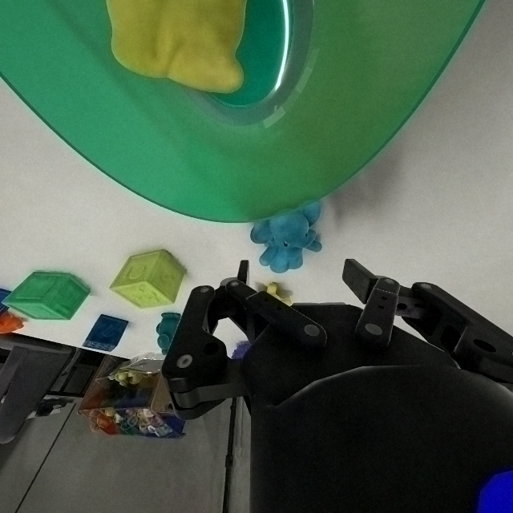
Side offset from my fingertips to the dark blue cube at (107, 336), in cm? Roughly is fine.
34 cm left
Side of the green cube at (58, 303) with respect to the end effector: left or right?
left
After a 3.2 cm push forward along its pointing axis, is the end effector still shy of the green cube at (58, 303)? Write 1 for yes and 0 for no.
1
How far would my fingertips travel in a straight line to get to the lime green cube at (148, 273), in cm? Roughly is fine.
approx. 17 cm
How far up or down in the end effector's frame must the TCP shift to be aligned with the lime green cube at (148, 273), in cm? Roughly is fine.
3 cm down
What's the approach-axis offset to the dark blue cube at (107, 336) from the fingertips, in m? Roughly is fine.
approx. 0.12 m
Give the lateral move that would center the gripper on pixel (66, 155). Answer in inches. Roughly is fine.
8 in left
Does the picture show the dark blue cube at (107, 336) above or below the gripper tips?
below
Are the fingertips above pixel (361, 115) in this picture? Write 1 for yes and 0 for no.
0
